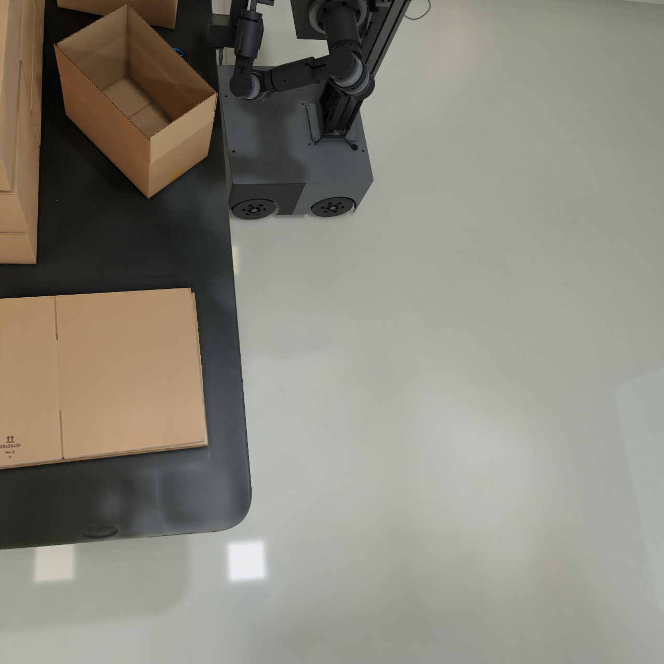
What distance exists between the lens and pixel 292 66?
1993 millimetres

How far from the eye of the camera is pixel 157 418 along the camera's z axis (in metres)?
1.89

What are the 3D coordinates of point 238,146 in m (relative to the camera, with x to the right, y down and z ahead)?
(-0.362, -0.722, 2.784)

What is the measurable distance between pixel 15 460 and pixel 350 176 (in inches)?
66.14

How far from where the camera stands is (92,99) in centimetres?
192.5

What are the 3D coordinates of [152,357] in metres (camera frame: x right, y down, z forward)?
(-0.486, 0.068, 1.939)

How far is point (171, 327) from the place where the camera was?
1.98 meters

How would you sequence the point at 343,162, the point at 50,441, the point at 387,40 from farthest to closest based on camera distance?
the point at 343,162 > the point at 387,40 > the point at 50,441

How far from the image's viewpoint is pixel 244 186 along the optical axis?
275.2cm

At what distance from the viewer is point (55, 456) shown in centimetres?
180.0

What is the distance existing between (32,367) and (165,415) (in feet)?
1.18

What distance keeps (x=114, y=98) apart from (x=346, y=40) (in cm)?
73.8

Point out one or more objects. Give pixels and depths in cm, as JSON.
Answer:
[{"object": "flat cardboard blank", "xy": [199, 358], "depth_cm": 198.6}, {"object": "open brown cardboard box", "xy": [134, 78], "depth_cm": 221.7}, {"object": "stacked brown box", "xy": [38, 86], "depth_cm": 207.4}, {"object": "flat carton", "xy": [50, 369], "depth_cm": 186.3}]

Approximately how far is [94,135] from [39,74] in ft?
0.80

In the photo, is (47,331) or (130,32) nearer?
(47,331)

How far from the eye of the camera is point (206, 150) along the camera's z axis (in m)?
2.18

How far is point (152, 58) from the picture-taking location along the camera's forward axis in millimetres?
2056

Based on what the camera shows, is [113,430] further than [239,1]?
No
